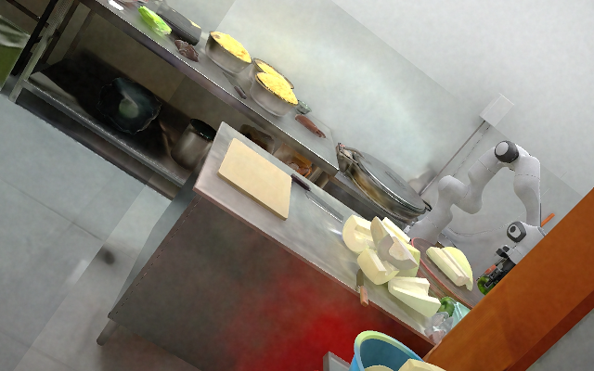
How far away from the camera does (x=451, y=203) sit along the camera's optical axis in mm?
2891

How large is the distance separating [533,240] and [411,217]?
1301 mm

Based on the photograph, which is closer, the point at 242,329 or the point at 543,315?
the point at 543,315

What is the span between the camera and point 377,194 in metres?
3.605

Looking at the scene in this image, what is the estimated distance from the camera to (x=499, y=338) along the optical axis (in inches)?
73.76

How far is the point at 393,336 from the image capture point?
2178 millimetres

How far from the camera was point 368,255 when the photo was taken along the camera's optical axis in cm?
218.9

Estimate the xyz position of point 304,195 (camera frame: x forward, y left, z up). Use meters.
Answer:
(2.561, -0.035, -0.043)

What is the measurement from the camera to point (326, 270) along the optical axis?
81.01 inches

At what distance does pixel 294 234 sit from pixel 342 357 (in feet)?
1.699

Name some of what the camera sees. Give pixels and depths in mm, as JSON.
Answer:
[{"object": "yellow food", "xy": [268, 82], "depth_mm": 3344}, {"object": "clear plastic bag", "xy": [446, 323], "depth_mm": 2205}, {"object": "cream cutting board", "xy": [265, 192], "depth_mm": 2247}]

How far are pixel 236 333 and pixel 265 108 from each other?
155.7 cm

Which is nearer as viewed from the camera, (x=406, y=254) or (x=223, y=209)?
(x=223, y=209)

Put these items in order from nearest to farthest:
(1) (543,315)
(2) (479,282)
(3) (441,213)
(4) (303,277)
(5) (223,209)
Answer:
(1) (543,315)
(5) (223,209)
(4) (303,277)
(2) (479,282)
(3) (441,213)

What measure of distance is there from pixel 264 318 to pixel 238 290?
0.153 metres

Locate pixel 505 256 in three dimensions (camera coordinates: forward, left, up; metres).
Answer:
(2.575, -0.926, -0.316)

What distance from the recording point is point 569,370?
1.769 meters

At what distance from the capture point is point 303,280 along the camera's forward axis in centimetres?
208.5
